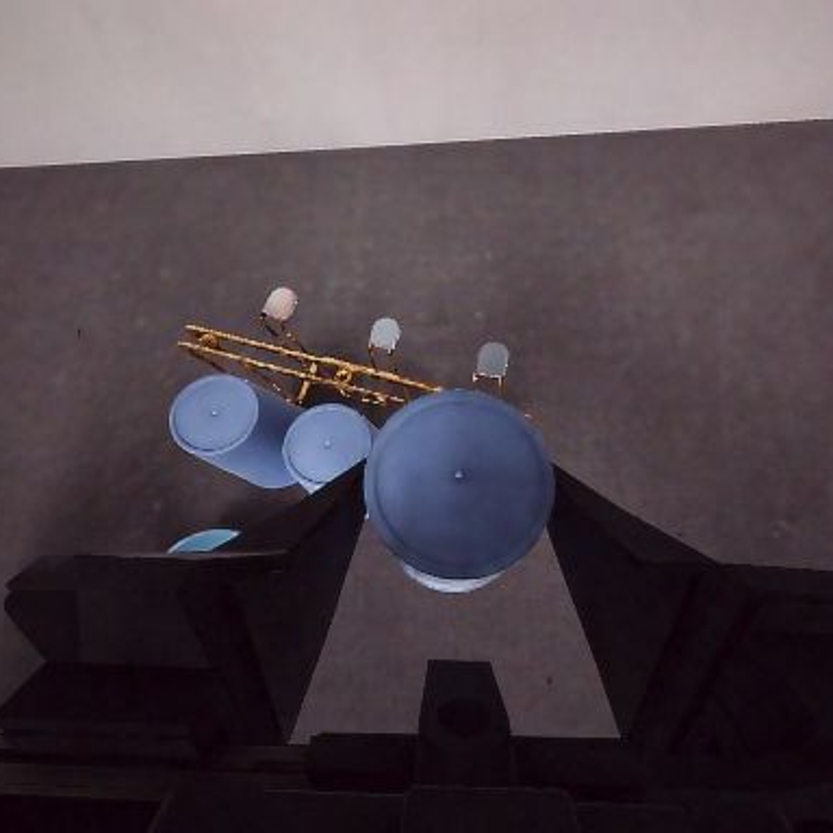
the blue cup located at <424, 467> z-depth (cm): 10
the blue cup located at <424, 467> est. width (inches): 2
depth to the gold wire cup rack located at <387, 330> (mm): 234
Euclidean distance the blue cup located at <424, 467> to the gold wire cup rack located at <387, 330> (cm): 16
